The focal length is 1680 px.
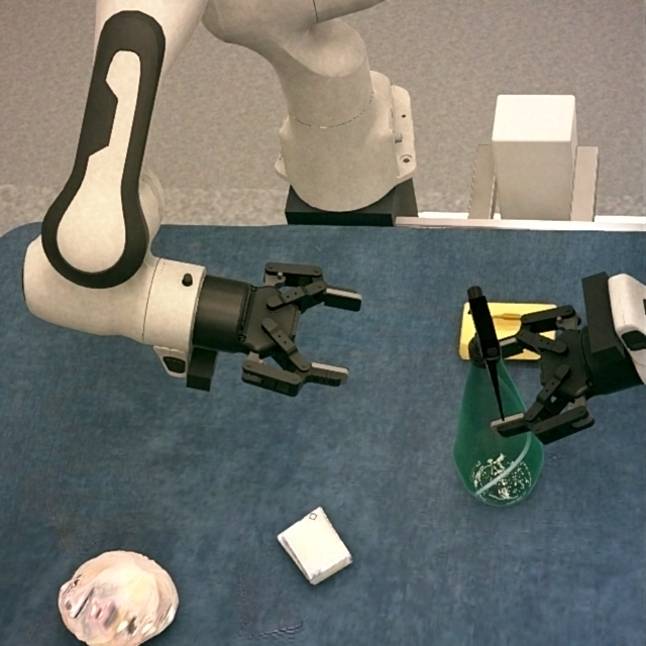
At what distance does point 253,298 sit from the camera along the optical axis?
1703 mm

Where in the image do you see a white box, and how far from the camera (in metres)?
(316,556), 1.829 metres

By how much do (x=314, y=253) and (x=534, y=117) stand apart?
0.331 metres

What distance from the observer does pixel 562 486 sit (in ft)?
6.093

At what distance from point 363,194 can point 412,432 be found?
358 mm

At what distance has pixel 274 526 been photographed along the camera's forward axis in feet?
6.179

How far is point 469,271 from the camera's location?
2057mm

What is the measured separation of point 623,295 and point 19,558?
75.8 cm

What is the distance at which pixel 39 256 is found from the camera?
1669mm

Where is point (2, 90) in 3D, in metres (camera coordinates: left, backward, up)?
(0.663, -3.471, 0.482)

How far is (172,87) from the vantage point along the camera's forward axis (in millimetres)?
3399

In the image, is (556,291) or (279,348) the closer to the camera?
(279,348)

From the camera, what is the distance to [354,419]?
195.3 centimetres

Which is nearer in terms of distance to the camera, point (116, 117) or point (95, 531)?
point (116, 117)

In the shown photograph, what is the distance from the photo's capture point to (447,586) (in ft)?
5.922

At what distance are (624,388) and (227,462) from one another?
1.635ft

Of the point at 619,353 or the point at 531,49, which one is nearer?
the point at 619,353

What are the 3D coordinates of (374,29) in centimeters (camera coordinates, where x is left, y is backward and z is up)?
(-10.6, -340.8, 59.6)
